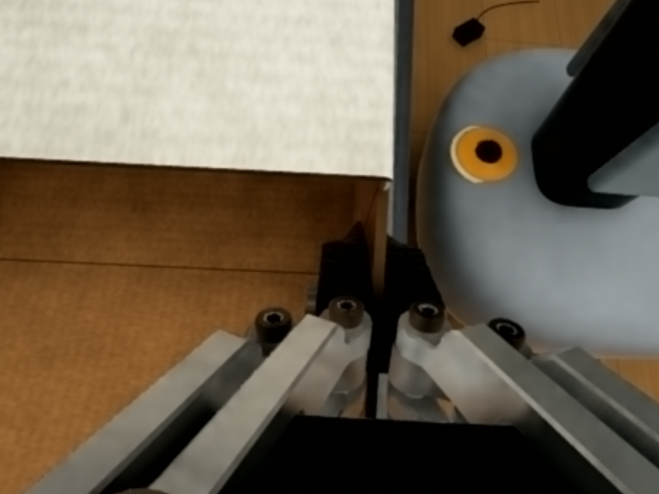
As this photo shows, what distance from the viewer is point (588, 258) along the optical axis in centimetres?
50.7

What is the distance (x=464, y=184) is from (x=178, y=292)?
48.7 centimetres

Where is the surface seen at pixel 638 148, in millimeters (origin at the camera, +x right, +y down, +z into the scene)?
(320, -102, 368)

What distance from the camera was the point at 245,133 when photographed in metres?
0.075

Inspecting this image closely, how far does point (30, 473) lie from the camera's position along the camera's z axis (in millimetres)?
154

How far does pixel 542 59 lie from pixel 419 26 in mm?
501

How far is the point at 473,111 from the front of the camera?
60.0cm

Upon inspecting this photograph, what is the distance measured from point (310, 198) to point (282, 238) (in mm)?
26

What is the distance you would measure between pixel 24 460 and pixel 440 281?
573 mm

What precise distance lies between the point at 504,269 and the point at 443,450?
1.721ft

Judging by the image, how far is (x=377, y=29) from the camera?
0.081m

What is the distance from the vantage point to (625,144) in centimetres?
40.0

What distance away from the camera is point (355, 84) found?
78 mm

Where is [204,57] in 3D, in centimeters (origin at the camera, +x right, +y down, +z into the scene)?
(-2.7, -4.1, 7.9)

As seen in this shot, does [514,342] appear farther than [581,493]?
Yes

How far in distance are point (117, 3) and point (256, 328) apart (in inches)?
3.09

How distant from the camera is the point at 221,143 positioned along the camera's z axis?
75mm

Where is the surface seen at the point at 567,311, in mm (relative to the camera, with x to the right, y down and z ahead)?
(330, 89, 494)

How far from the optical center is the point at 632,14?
0.360 m
